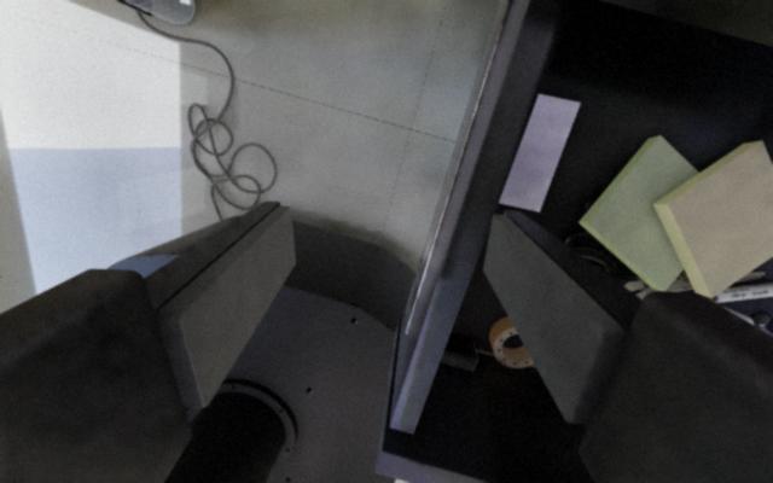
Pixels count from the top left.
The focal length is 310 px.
* **the surface at <708, 145> forward separation from the fingertips along the approach axis:** 15 centimetres
* **left/right shift for the pale yellow notepad at <720, 219>:** Right by 22 centimetres
* **fingertip-to-scissors at <606, 265> lateral offset:** Right by 16 centimetres
* **the pale green notepad at <623, 203> L/R of the jaws:** Right
* **side shift to align with the surface at <708, 145>:** Right by 22 centimetres
